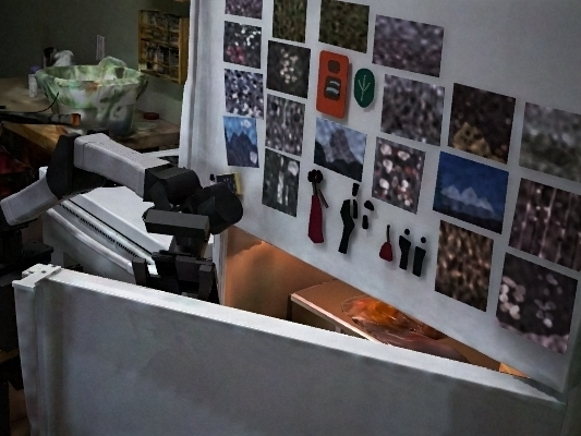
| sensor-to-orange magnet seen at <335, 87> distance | 100.0 centimetres |
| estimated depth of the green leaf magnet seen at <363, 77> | 96.2 centimetres |
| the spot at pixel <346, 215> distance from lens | 103.1 centimetres |
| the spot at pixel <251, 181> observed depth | 119.0 centimetres |
